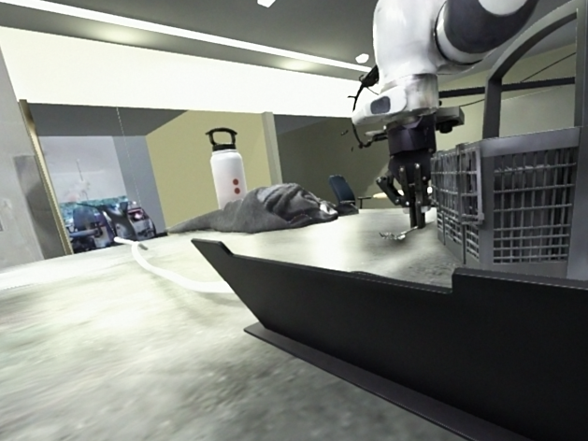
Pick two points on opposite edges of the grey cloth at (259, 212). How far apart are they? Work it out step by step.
True size ~ 11.4 cm
Endpoints: (257, 187), (262, 232)
Size in the image = sqrt((262 - 257)**2 + (232 - 187)**2) = 45 px
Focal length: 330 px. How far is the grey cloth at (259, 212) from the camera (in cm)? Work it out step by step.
Depth = focal length * true size / size in the image = 330 * 11.4 / 45 = 83.6 cm
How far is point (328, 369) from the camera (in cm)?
18.6
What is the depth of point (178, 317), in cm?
30.1
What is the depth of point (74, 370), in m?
0.226
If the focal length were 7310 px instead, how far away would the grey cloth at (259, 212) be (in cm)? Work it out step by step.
Depth = focal length * true size / size in the image = 7310 * 11.4 / 45 = 1851.9 cm
